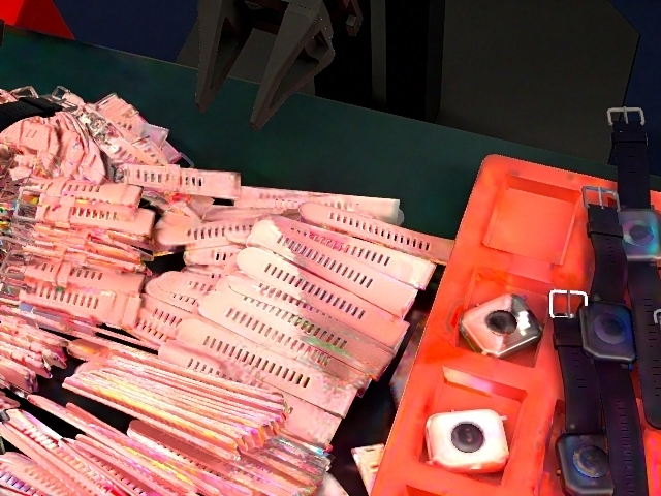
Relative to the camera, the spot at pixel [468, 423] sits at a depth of 27.3 inches.
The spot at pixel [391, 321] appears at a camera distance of 29.8 inches.
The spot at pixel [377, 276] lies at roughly 30.3 inches from the camera.
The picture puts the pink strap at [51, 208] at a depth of 31.0 inches.
